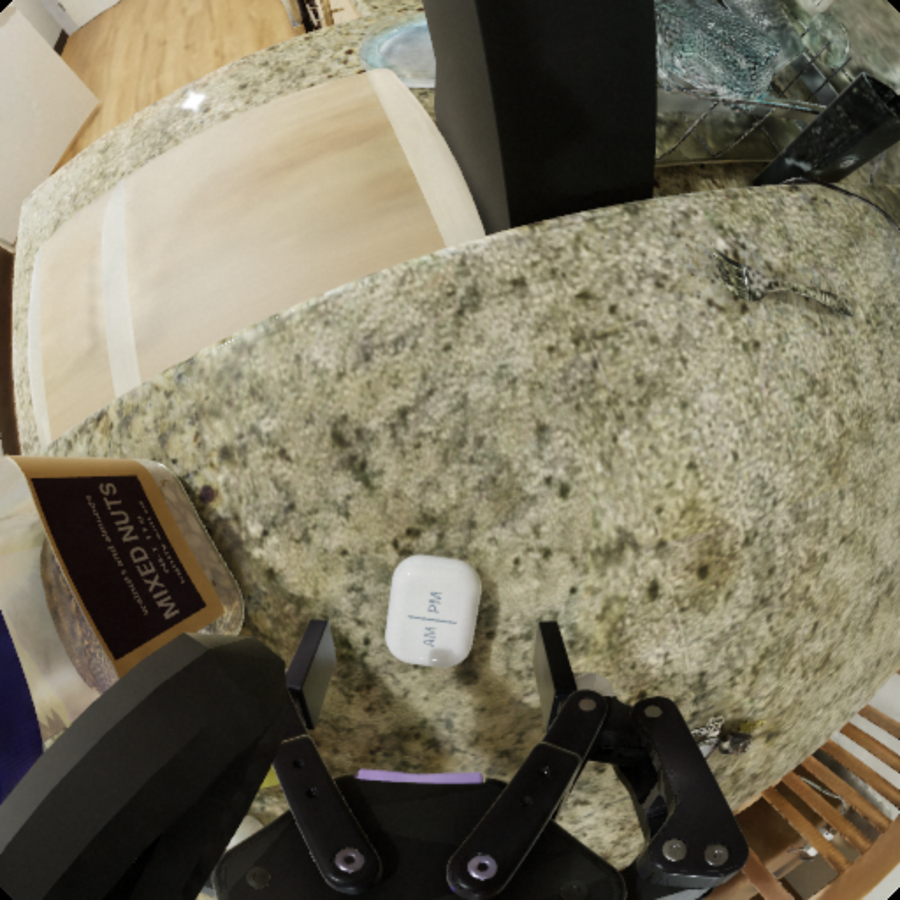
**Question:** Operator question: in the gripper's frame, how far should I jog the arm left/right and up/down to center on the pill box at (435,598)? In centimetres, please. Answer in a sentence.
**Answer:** The in-plane displacement from the gripper axis to the pill box at (435,598) amounts to 0.1 cm left and 1.4 cm down.

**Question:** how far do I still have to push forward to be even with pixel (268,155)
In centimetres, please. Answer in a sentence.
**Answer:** Only counting the approach direction, pixel (268,155) is forward of the fingertip plane by 24.5 cm.

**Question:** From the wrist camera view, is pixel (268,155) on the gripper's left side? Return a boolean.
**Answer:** True

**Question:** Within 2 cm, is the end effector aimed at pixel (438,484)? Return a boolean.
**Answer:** False

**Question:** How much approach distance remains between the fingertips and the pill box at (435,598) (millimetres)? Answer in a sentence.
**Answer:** Ignoring sideways offset, the pill box at (435,598) is ahead of the fingertips along the tool axis by 43 mm.

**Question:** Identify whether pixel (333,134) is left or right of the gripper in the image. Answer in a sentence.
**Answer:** From the hand's current position, pixel (333,134) is to the left.

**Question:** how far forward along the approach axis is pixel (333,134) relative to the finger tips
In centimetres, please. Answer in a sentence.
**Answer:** Only counting the approach direction, pixel (333,134) is forward of the fingertip plane by 25.1 cm.

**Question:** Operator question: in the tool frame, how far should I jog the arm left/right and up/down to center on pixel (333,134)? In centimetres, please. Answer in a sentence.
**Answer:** To line the gripper up with pixel (333,134) in its own frame, it should move 10.3 cm left and 31.2 cm up.

